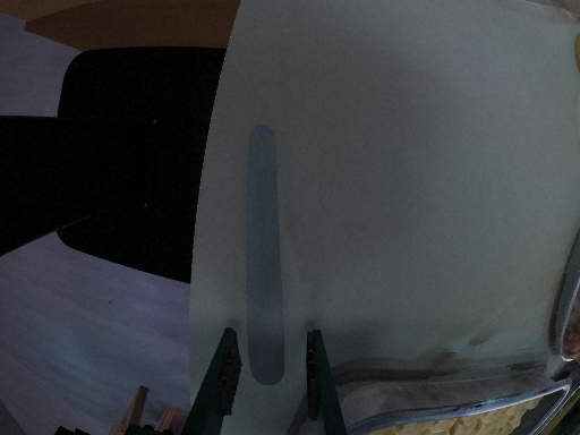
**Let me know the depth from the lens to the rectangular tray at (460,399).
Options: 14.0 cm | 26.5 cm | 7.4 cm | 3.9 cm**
14.0 cm

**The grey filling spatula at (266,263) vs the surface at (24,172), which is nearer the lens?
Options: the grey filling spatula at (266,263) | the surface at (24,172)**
the grey filling spatula at (266,263)

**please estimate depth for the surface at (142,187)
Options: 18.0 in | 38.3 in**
18.0 in

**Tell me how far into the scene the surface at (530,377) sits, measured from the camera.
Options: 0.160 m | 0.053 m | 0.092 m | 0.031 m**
0.160 m

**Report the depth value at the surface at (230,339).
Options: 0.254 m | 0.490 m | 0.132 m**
0.132 m

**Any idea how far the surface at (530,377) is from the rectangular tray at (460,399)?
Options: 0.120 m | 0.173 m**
0.120 m

